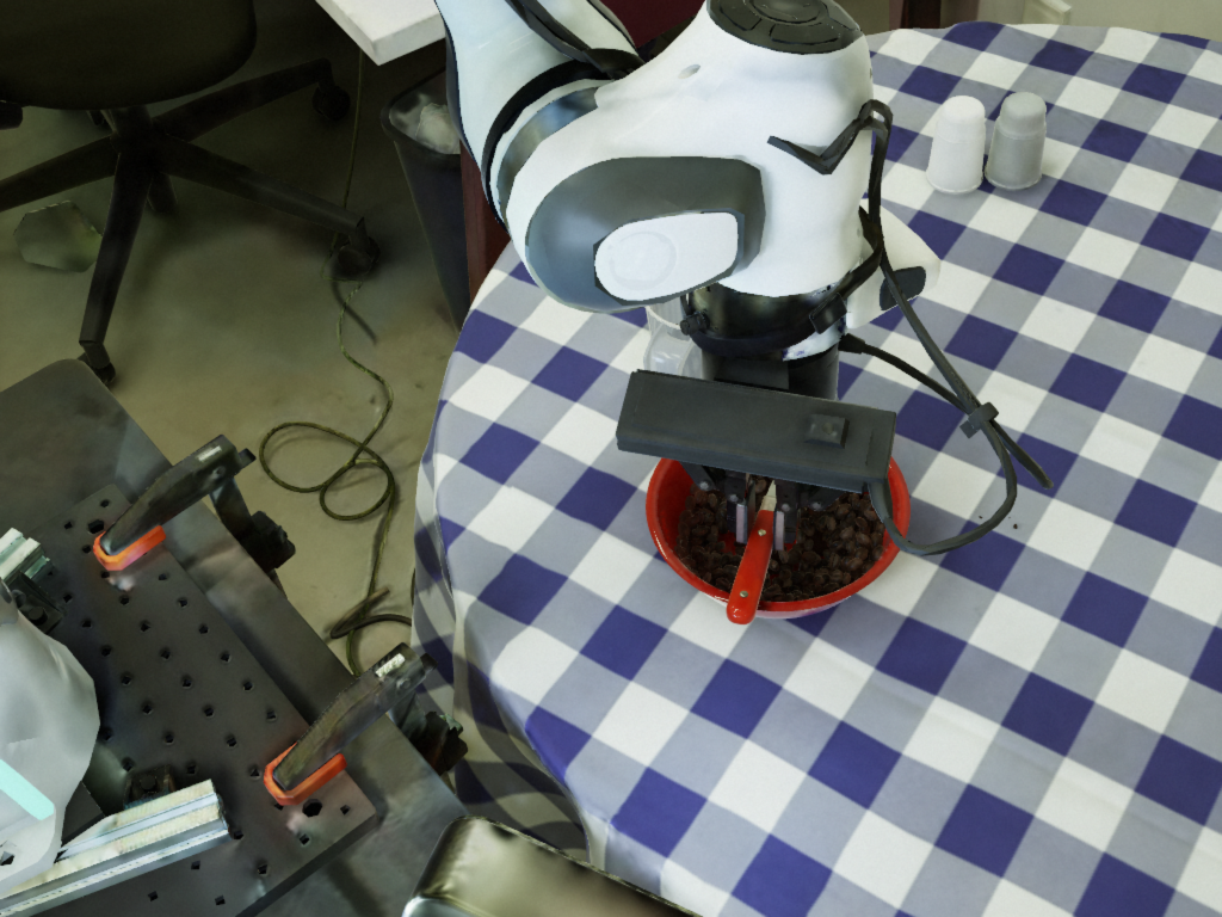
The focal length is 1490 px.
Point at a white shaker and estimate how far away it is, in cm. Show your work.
Location: (950, 159)
Edge pixels: (953, 194), (959, 95)
Apparent span = sqrt((959 - 953)^2 + (194 - 95)^2) = 99 px
Physical span: about 7.7 cm
Distance from the camera = focal length * physical span / apparent span = 1490 * 7.7 / 99 = 115.9 cm
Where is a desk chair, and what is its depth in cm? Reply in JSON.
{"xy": [65, 37], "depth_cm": 195.9}
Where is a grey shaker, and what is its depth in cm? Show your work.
Location: (1019, 172)
Edge pixels: (1011, 190), (1021, 91)
Apparent span = sqrt((1021 - 1011)^2 + (190 - 91)^2) = 100 px
Physical span: about 7.7 cm
Distance from the camera = focal length * physical span / apparent span = 1490 * 7.7 / 100 = 114.7 cm
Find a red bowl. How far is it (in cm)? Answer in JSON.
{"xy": [659, 492], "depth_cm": 94.4}
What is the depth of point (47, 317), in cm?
228.3
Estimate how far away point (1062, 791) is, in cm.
85.0
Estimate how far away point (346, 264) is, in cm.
226.6
